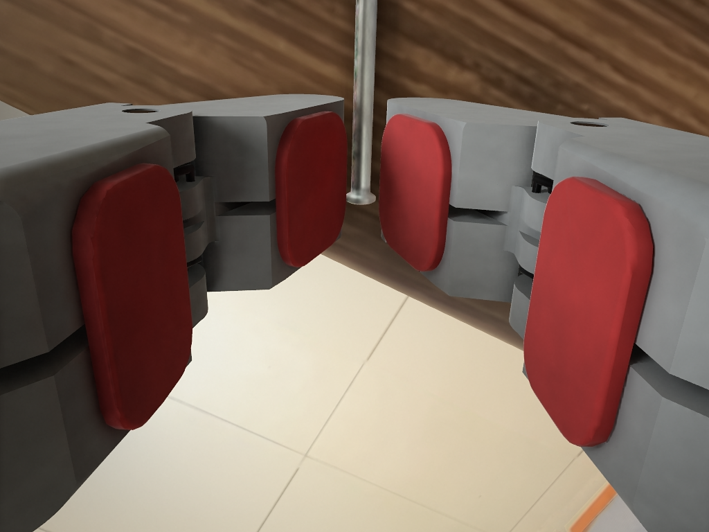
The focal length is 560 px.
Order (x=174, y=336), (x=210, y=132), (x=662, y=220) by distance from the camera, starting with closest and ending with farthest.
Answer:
(x=662, y=220)
(x=174, y=336)
(x=210, y=132)

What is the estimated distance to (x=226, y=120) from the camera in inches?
3.88

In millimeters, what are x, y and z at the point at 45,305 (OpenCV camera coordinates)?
(-29, 4, 53)

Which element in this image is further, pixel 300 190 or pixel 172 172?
pixel 300 190

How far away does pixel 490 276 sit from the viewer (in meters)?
0.108

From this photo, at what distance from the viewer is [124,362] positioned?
6.3cm

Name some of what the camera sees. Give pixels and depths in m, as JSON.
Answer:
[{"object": "precision screwdriver", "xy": [361, 66], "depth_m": 0.138}]

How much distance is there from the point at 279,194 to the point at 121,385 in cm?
5.3

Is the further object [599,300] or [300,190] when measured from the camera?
[300,190]

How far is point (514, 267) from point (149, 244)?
0.068 metres

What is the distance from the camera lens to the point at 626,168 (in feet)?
0.200

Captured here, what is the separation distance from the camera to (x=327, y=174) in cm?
12.2

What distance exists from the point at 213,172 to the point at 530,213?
0.057 metres

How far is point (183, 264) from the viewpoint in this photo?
0.077m

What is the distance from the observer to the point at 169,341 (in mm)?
74

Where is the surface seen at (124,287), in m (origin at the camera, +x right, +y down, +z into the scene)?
(-0.026, 0.002, 0.062)

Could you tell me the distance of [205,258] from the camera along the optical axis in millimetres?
108

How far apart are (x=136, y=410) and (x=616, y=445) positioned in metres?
0.056
